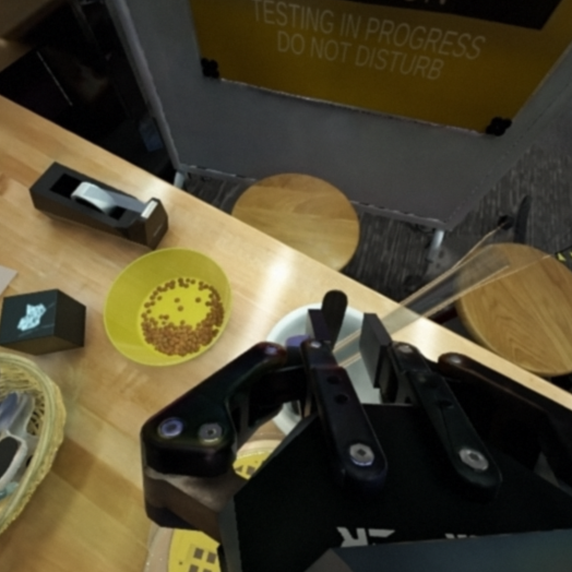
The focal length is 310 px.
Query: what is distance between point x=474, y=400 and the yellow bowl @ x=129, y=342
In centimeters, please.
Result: 29.4 centimeters
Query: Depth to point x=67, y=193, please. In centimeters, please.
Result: 35.8 centimeters
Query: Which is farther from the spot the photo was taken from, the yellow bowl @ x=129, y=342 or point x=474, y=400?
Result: the yellow bowl @ x=129, y=342
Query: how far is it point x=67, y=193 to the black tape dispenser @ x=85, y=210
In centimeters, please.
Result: 4.7 centimeters
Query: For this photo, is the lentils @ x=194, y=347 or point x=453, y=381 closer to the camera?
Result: point x=453, y=381
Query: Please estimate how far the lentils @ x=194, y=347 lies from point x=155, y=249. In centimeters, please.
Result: 13.5 centimeters
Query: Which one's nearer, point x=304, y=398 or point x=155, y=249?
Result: point x=304, y=398
